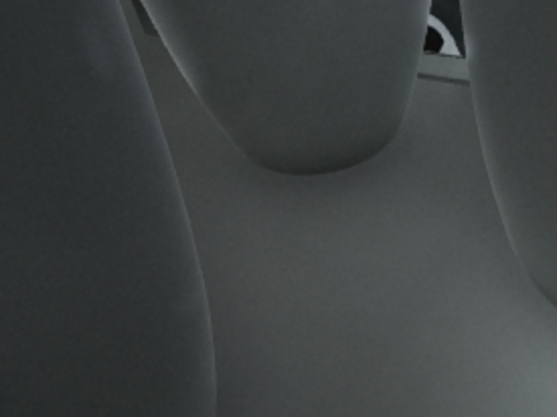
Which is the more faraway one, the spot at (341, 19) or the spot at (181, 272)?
The spot at (341, 19).
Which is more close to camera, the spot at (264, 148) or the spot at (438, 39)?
The spot at (264, 148).
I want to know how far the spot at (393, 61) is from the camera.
About 135 millimeters.
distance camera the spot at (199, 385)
About 76 millimeters.
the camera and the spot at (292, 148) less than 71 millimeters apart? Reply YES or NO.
NO.
